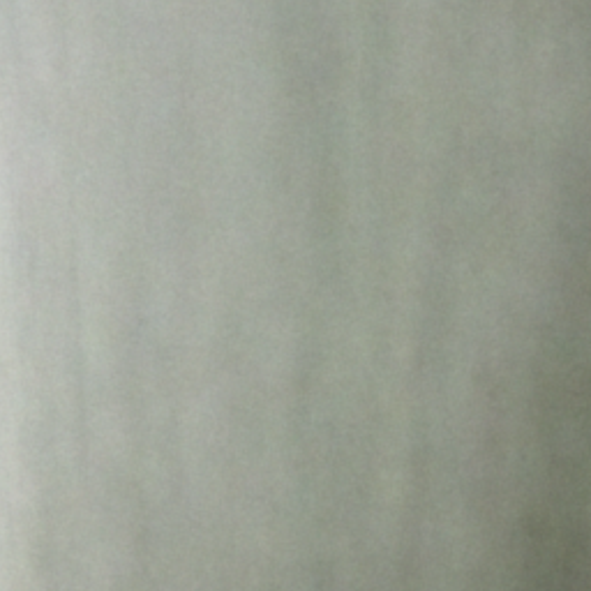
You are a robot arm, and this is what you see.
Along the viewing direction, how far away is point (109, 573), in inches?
The range from the camera to point (109, 573) is 2 in.
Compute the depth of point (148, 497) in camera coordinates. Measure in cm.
Looking through the camera, point (148, 497) is about 4 cm away.
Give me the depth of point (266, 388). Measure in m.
Point (266, 388) lies at roughly 0.04 m from the camera.
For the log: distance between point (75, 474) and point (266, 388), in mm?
The direct distance between point (75, 474) and point (266, 388) works out to 9 mm.
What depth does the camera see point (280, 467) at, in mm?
Point (280, 467) is at a depth of 40 mm.
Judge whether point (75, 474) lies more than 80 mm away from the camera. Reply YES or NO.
NO
